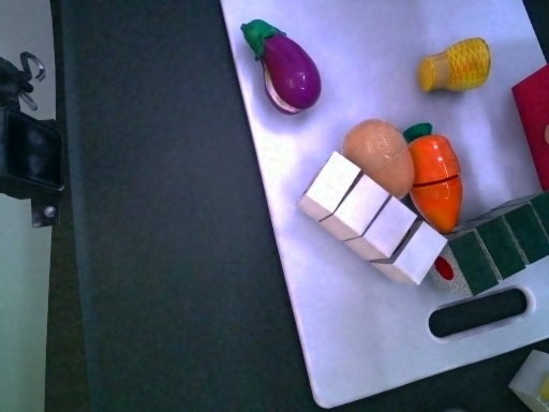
Q: i need the depth for pixel [57, 31]
Reply in plain English.
A: It's roughly 25.0 centimeters from the lens.
Q: i need the depth for the white segmented block located at [324, 191]
Reply in plain English.
A: It's roughly 20.5 centimeters from the lens.
Q: i need the depth for the eggplant located at [298, 65]
Reply in plain English.
A: It's roughly 22.1 centimeters from the lens.
Q: i need the depth for pixel [130, 355]
Reply in plain English.
A: It's roughly 21.5 centimeters from the lens.
Q: i need the depth for the green sushi roll located at [503, 252]
Reply in plain English.
A: It's roughly 21.2 centimeters from the lens.
